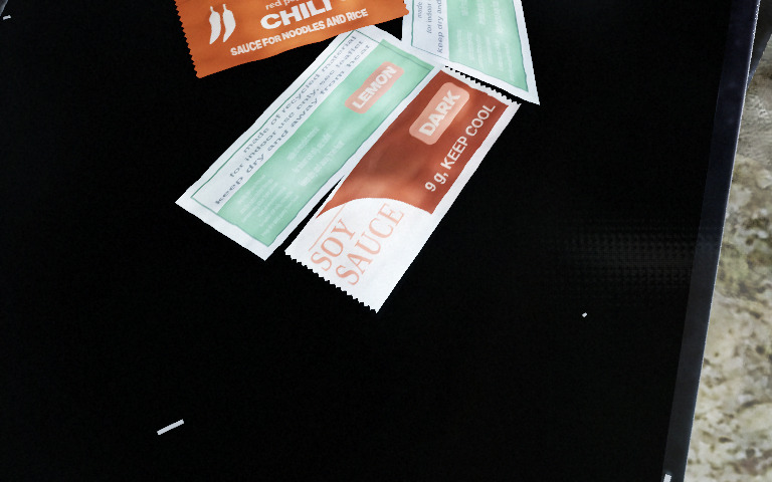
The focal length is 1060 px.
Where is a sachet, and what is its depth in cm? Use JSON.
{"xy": [409, 155], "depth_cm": 35.3}
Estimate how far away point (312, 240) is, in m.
0.343
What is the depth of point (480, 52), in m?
0.368
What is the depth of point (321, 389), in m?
0.323
